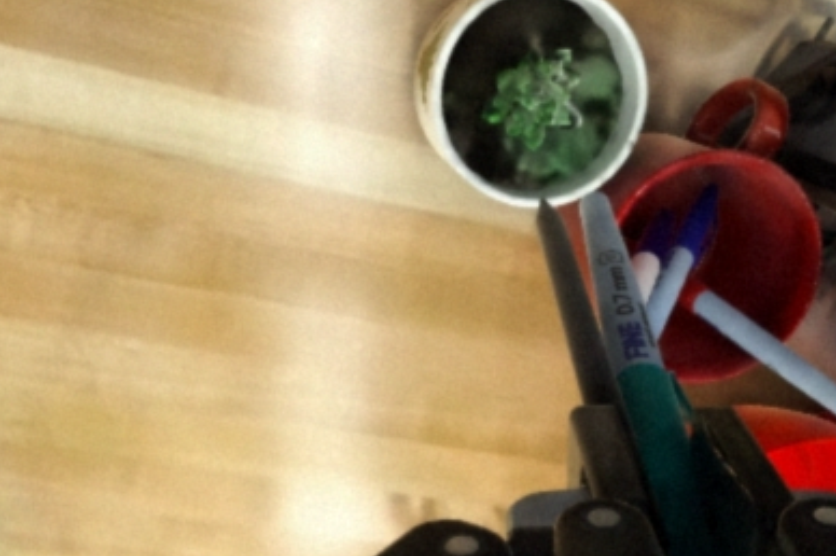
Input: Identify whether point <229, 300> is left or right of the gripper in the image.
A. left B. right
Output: A.
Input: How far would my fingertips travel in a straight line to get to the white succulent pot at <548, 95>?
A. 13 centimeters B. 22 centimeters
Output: B.
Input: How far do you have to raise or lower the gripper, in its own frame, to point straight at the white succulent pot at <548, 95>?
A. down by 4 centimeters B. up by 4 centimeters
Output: B.
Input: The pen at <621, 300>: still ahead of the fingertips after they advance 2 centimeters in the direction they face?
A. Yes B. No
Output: A.
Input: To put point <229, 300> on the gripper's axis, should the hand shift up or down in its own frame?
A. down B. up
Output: A.
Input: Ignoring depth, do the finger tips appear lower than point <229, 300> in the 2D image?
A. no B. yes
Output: B.
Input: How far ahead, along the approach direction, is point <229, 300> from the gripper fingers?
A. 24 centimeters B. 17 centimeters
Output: A.
